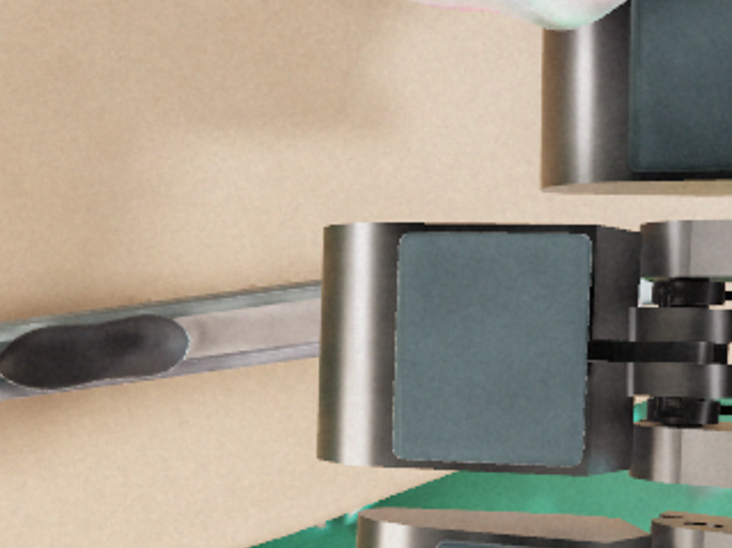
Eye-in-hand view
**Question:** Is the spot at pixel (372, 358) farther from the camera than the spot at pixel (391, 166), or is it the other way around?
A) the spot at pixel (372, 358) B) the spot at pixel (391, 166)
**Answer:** B

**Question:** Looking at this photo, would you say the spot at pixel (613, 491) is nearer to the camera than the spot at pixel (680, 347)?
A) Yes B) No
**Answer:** B

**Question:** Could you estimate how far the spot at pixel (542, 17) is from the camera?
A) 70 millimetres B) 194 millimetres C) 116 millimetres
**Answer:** C

